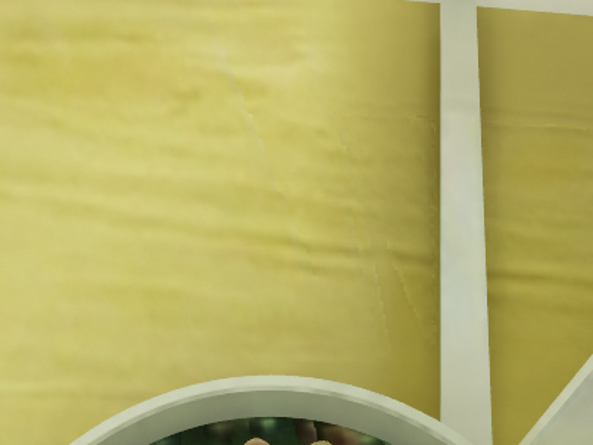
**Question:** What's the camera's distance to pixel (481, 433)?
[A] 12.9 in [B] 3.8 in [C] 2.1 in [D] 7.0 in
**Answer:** [D] 7.0 in

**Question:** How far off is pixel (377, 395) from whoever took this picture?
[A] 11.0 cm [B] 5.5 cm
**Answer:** [A] 11.0 cm

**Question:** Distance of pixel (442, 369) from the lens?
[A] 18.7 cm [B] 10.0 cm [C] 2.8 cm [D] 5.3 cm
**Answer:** [A] 18.7 cm

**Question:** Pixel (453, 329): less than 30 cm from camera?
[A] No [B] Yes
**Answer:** [B] Yes

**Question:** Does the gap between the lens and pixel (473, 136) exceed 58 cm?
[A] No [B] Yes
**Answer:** [A] No

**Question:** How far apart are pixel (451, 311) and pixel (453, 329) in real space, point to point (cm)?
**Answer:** 0.5 cm.

